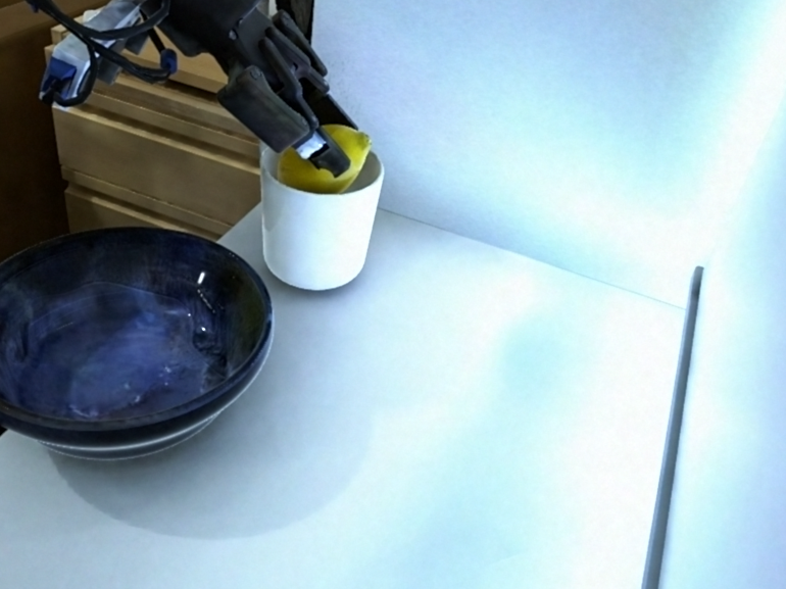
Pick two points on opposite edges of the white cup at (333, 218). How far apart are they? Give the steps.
Actual size ≈ 8.3 cm
Edges: (262, 212), (372, 222)
Apparent size = √((372 − 262)² + (222 − 212)²) = 110 px
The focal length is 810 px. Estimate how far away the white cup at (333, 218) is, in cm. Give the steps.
Distance from the camera = focal length × actual size / apparent size = 810 × 8.3 / 110 = 61.1 cm
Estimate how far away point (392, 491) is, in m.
0.49
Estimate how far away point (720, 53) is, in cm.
56.8
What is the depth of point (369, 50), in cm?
67.0
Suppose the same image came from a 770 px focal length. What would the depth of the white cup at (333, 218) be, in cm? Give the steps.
Distance from the camera = focal length × actual size / apparent size = 770 × 8.3 / 110 = 58.1 cm
